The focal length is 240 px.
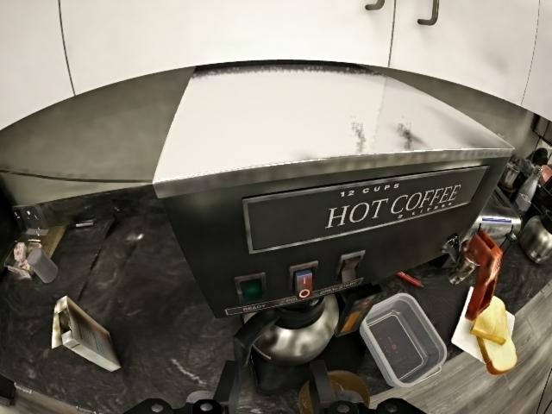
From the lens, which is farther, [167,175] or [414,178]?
[414,178]

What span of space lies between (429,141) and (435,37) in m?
0.277

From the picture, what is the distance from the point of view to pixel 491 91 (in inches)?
11.02

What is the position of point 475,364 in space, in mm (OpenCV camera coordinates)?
(1251, 986, 917)

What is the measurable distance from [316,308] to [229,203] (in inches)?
10.84

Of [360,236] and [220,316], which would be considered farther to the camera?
[220,316]

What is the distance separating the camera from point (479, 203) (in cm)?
13.8

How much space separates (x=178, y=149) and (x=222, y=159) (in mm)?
21

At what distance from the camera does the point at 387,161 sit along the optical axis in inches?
3.48

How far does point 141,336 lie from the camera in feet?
1.361

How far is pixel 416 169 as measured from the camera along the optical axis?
3.79 inches

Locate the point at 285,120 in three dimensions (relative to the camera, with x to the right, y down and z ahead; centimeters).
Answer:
(0.5, -4.0, 10.6)

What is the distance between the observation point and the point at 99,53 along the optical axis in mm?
182

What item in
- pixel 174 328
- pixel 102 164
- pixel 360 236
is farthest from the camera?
pixel 102 164

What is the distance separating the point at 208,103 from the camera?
0.130m

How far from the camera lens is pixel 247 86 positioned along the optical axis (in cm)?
15.8

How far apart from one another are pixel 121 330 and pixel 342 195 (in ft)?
1.870
